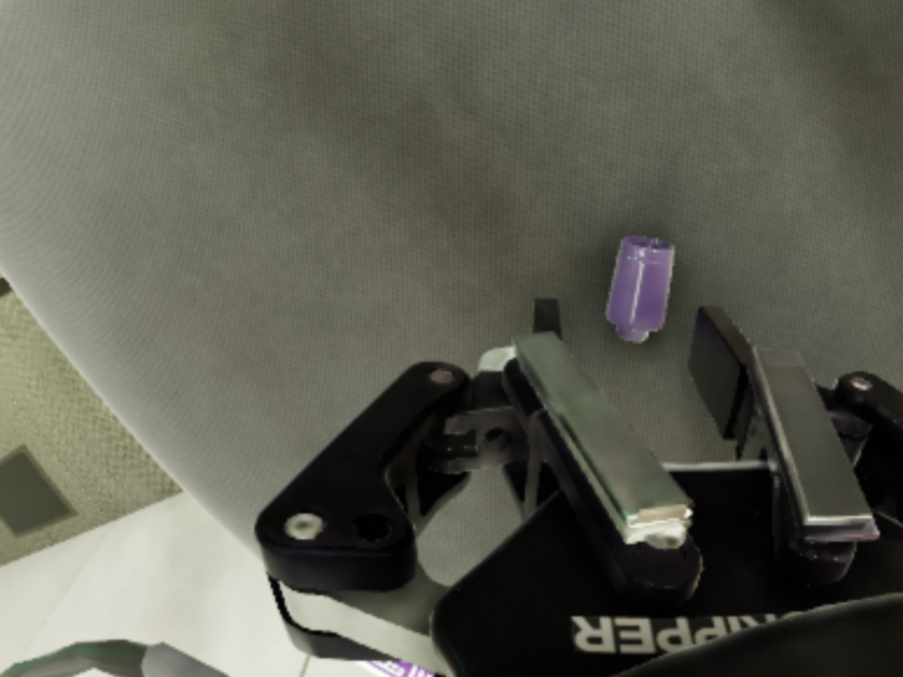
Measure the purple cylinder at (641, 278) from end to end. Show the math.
True size: about 3.1 cm
Edges: (631, 340), (648, 238)
Size in the image = sqrt((648 - 631)^2 + (340 - 238)^2) = 103 px
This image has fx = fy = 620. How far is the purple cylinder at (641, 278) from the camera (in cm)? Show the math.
Distance = focal length * true size / size in the image = 620 * 3.1 / 103 = 18.7 cm
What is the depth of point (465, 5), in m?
0.161
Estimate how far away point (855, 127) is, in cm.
17.1
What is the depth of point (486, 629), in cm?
6.7
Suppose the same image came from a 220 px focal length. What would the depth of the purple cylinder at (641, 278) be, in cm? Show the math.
Distance = focal length * true size / size in the image = 220 * 3.1 / 103 = 6.6 cm
